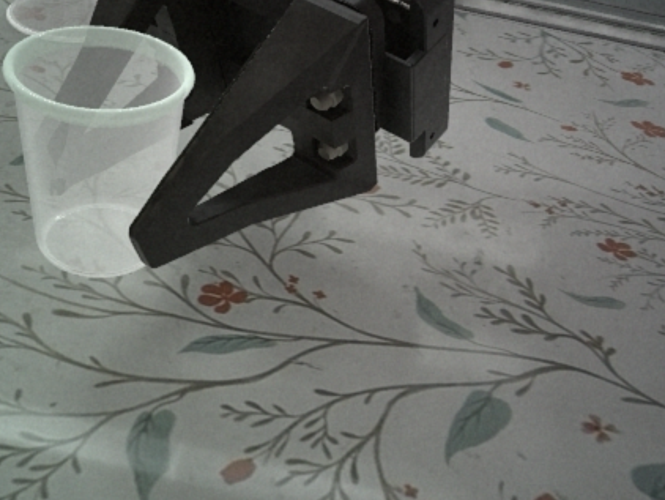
**Looking at this photo, what's the depth of the point at 416,250?**
0.308m

**From where this photo was taken, how far away is the point at 634,237?**
0.339m

**What distance is the translucent container @ 74,125 from the camera at?**
0.183m

**How far is it from the translucent container @ 74,125 over to the point at 323,43?**
0.064m

**How far does the camera sit from the point at 462,185?**
0.350m

**whats closer to the camera the point at 323,43 or the point at 234,333**
The point at 323,43

**How far from the camera would you say the point at 408,391 is?**
0.250m

